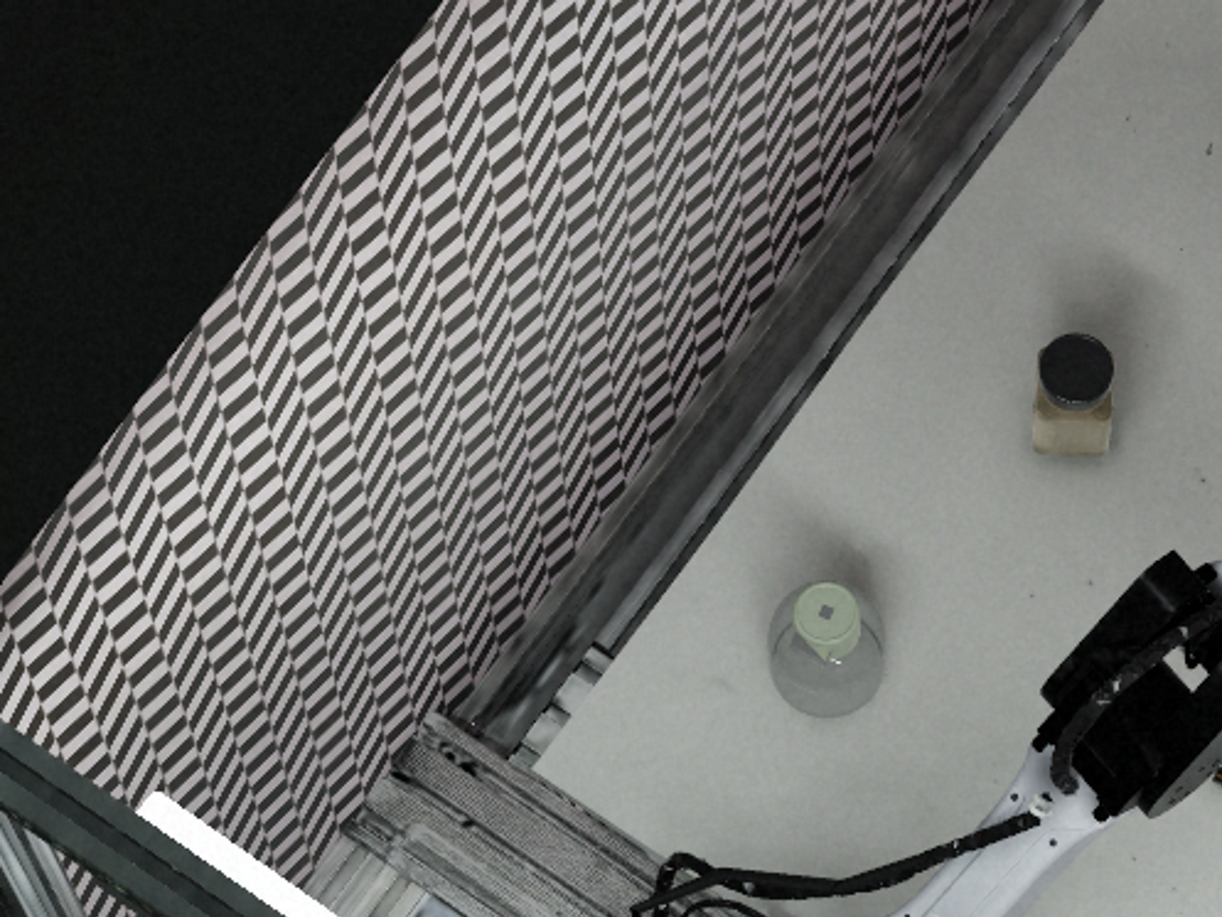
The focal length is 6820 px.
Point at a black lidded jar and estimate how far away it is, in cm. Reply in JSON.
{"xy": [1087, 438], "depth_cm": 394.4}
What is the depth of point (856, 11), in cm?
383.0
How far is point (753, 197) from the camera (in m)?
3.886
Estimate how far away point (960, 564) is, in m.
3.967
